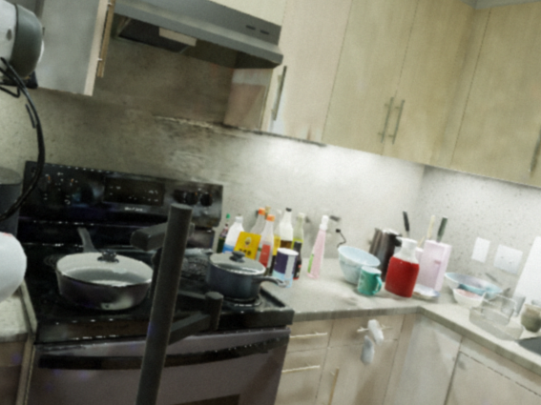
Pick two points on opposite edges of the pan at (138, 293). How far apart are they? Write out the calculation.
Real size ≈ 21.7 cm
Opposite edges: (59, 287), (143, 298)
Size in pixels = sqrt((143 - 59)^2 + (298 - 287)^2) = 85 px
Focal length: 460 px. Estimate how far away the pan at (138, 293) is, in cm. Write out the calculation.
Distance from the camera = focal length * real size / size in pixels = 460 * 21.7 / 85 = 117.4 cm
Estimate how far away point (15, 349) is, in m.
1.143
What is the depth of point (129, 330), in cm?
114.9
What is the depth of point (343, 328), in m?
1.756
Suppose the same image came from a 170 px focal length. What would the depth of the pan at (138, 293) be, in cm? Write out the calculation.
Distance from the camera = focal length * real size / size in pixels = 170 * 21.7 / 85 = 43.4 cm
